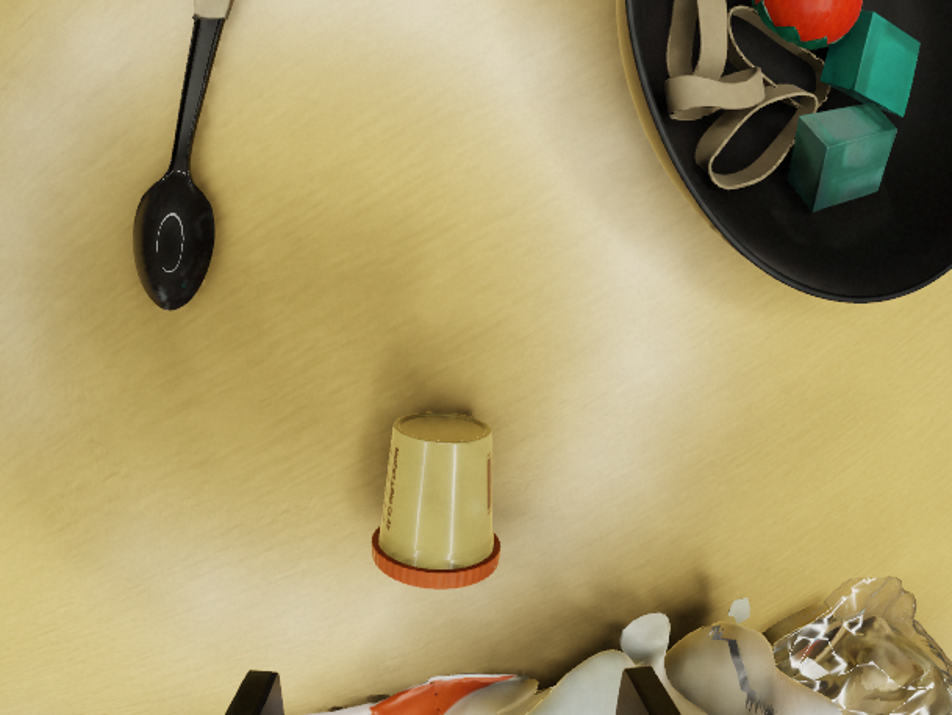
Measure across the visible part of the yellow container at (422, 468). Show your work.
Physical size: about 3.9 cm
Edge pixels: (386, 487), (492, 494)
Size in the image = sqrt((492 - 386)^2 + (494 - 487)^2) = 106 px
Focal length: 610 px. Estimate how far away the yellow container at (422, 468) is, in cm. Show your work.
Distance = focal length * physical size / size in the image = 610 * 3.9 / 106 = 22.4 cm
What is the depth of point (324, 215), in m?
0.22
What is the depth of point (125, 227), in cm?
21.7
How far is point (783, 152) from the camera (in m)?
0.19
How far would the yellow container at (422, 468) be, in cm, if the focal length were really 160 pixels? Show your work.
Distance = focal length * physical size / size in the image = 160 * 3.9 / 106 = 5.9 cm
